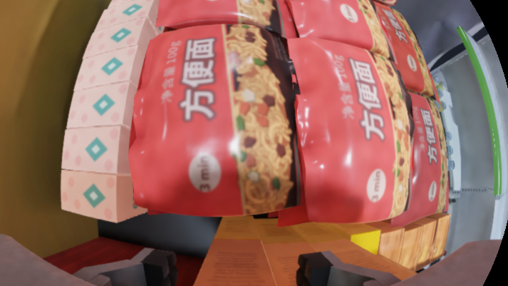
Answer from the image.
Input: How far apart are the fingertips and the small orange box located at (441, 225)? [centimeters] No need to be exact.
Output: Looks like 31 centimeters.
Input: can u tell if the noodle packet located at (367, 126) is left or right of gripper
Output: I'm going with right.
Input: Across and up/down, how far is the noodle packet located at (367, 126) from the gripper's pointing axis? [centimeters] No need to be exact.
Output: It's 10 centimeters right and 8 centimeters up.
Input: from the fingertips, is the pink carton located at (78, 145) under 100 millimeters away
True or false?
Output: false
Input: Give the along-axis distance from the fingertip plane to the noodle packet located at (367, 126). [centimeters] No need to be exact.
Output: The noodle packet located at (367, 126): 5 centimeters.
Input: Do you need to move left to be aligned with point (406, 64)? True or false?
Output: false
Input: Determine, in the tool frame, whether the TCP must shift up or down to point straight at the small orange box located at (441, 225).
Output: It's down in the gripper's frame.
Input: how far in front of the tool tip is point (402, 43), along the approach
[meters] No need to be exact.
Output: 0.09 meters in the pointing direction.
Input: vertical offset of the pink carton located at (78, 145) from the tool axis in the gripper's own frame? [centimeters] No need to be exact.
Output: Move the gripper 7 centimeters up.
